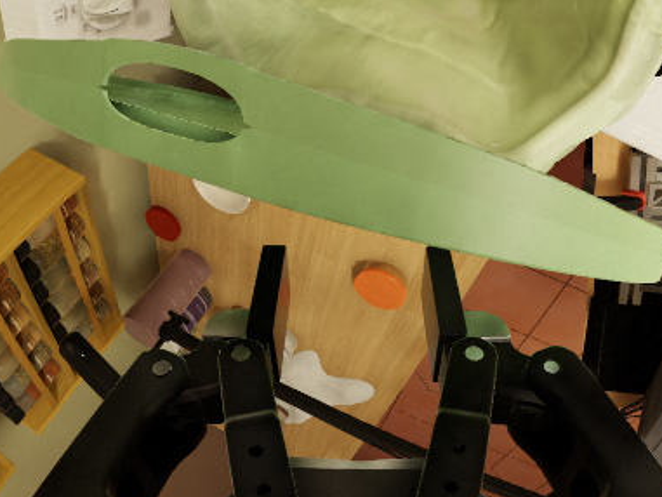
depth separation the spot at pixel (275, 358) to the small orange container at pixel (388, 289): 62 centimeters.
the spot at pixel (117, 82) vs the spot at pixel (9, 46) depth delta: 11 centimeters.
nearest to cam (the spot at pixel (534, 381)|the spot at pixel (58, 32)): The spot at pixel (534, 381).
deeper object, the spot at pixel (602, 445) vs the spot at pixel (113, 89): The spot at pixel (113, 89).
